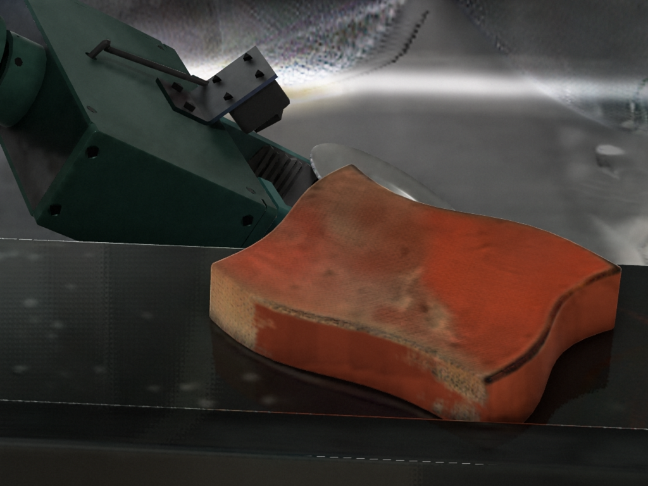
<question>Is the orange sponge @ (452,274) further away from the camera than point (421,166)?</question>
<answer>No.</answer>
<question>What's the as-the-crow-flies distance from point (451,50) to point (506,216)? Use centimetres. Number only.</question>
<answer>12.6</answer>
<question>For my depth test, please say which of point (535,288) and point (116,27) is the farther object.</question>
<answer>point (116,27)</answer>
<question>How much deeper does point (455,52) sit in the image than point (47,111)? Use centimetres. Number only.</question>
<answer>25.9</answer>
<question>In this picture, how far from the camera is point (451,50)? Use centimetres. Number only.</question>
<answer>95.0</answer>
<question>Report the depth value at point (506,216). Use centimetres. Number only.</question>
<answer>86.4</answer>
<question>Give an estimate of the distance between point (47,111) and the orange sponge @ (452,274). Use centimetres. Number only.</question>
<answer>19.6</answer>
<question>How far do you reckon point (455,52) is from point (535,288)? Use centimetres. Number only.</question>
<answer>39.7</answer>
